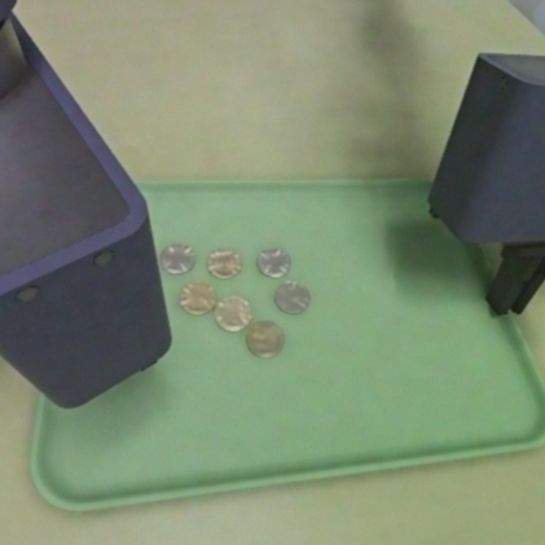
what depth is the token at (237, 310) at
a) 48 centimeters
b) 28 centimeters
b

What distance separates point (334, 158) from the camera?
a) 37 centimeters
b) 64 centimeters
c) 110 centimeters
a

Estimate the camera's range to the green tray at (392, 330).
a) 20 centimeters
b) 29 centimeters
b

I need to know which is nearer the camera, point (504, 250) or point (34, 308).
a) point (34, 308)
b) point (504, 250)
a

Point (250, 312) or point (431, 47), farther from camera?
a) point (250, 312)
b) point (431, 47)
b

